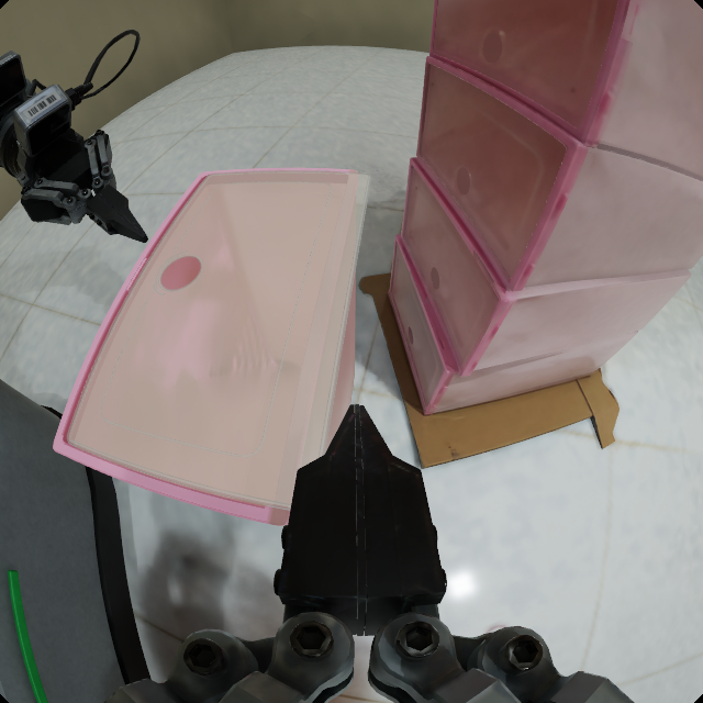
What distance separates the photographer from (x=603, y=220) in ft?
0.541

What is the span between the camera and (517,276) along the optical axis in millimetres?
201

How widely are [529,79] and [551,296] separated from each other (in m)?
0.152

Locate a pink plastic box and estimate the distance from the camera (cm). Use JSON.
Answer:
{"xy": [265, 382], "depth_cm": 12.3}

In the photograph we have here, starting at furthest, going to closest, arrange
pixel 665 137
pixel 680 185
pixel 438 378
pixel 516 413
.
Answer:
pixel 516 413
pixel 438 378
pixel 680 185
pixel 665 137

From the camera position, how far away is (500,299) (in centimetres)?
21.3

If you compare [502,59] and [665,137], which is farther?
[502,59]

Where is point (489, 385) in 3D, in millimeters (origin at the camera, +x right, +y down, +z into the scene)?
(158, 38, 364)

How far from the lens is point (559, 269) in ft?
0.666

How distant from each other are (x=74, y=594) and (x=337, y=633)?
0.340 meters

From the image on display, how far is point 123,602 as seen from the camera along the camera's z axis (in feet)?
0.756

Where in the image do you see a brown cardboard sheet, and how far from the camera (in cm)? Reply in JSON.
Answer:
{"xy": [533, 420], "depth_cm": 40.7}

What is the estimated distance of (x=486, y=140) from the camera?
19.3 centimetres

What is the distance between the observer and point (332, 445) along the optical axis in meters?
0.071

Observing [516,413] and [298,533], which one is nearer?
[298,533]

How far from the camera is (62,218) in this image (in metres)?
0.181

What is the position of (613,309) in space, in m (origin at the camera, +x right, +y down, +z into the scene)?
(0.257, -0.041, 0.261)

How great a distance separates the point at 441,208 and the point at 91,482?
45.6cm

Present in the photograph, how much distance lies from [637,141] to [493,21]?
0.120 meters
